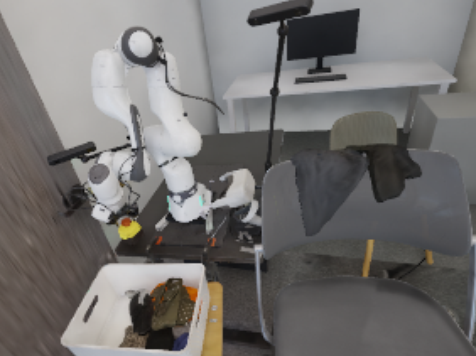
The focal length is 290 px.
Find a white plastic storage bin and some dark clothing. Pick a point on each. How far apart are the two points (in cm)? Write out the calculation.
White plastic storage bin: at (90, 338), depth ≈ 94.7 cm
Dark clothing: at (387, 166), depth ≈ 73.0 cm
Gap in the image plane ≈ 98.6 cm
Depth gap = 94.7 - 73.0 = 21.7 cm
Straight-line distance = sqrt(gap in the image plane^2 + depth gap^2) = sqrt(98.6^2 + 21.7^2) = 101.0 cm
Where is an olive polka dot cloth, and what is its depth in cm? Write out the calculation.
Position in the image: (167, 307)
Opposite edges: (163, 327), (167, 278)
Size in the image = sqrt((167 - 163)^2 + (327 - 278)^2) = 49 px
Physical size ≈ 15.2 cm
Depth = focal length * physical size / size in the image = 290 * 15.2 / 49 = 90.0 cm
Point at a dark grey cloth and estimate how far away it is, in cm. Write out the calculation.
Position in the image: (326, 171)
Opposite edges: (299, 194), (359, 182)
Size in the image = sqrt((359 - 299)^2 + (194 - 182)^2) = 61 px
Physical size ≈ 15.2 cm
Depth = focal length * physical size / size in the image = 290 * 15.2 / 61 = 72.3 cm
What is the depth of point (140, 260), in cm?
213.4
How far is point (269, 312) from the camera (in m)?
1.68
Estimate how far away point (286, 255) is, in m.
2.01
